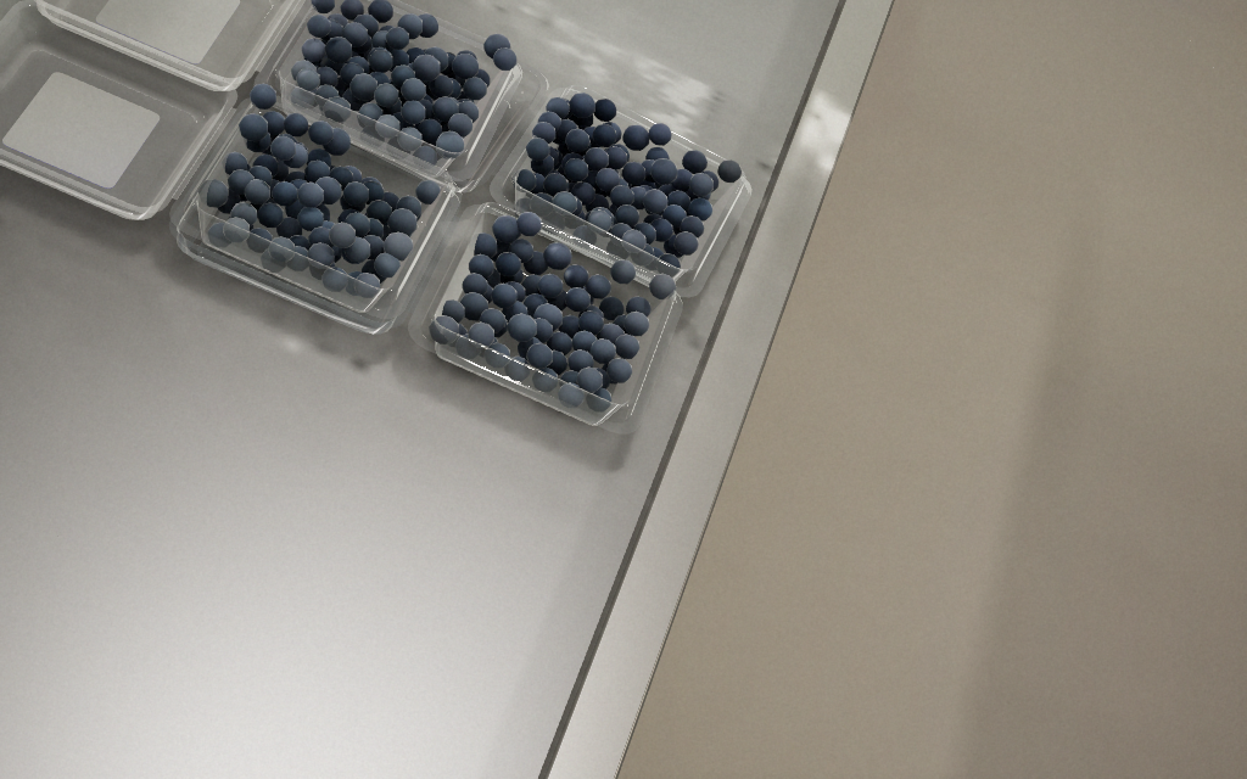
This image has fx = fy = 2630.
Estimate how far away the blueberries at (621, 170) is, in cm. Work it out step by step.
True size ≈ 10.4 cm
Edges: (534, 125), (710, 216)
Size in the image = √((710 - 534)² + (216 - 125)²) = 198 px
Depth = focal length · true size / size in the image = 2630 · 10.4 / 198 = 138.1 cm
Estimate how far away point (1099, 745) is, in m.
2.48
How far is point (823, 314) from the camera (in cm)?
277.2
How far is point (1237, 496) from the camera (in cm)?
280.2
